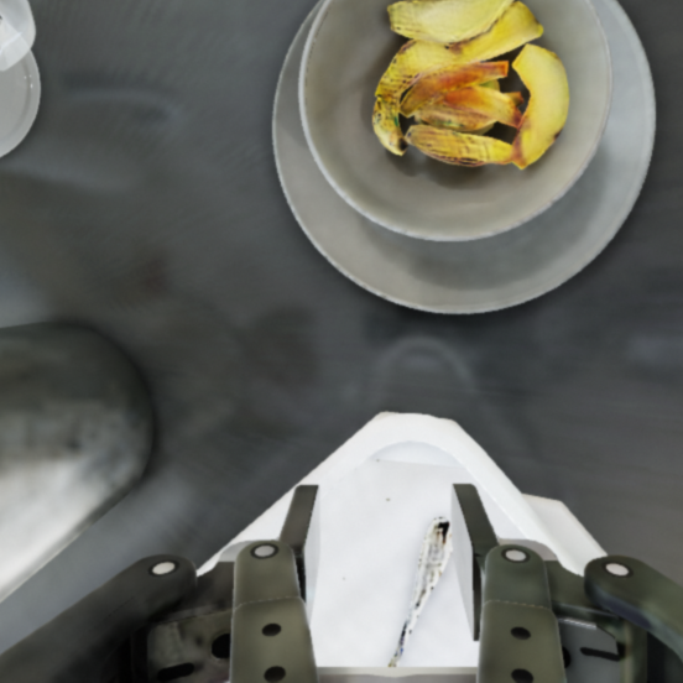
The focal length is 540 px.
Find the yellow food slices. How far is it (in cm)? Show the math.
Pixel: (480, 26)
Opposite edges: (392, 60), (567, 82)
Size in the image = √((567 - 392)² + (82 - 60)²) = 176 px
Actual size ≈ 8.8 cm
Depth = focal length × actual size / size in the image = 540 × 8.8 / 176 = 27.0 cm
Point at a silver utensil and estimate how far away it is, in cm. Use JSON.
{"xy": [434, 551], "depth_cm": 32.1}
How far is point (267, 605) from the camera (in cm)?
8.8
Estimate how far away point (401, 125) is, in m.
0.31
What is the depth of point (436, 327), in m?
0.32
